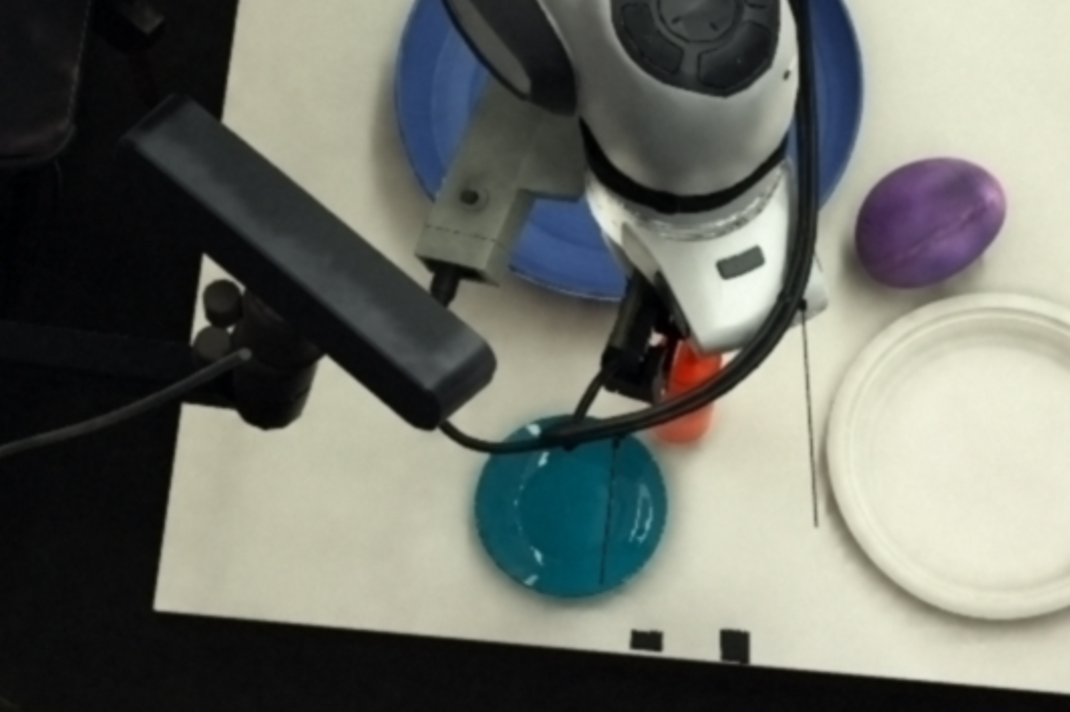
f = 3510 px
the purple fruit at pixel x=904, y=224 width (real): 8 centimetres
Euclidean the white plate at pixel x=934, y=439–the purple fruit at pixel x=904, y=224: 11 centimetres
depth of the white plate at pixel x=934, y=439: 183 centimetres
